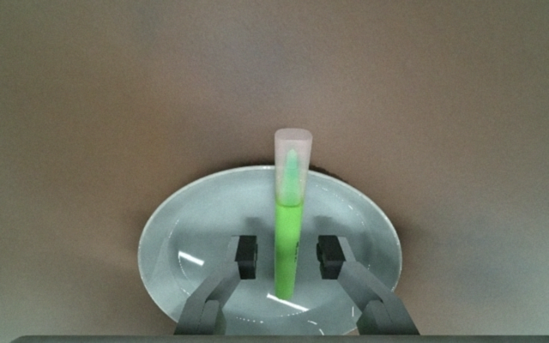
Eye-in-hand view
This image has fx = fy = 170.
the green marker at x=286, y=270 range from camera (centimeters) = 11.3
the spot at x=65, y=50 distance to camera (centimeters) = 8.9
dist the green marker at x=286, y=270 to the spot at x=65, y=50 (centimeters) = 17.6
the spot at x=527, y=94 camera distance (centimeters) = 9.6
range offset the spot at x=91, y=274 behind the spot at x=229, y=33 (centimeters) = 6.9
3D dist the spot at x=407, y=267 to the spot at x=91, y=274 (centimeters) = 28.3
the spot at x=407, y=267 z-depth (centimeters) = 14.9
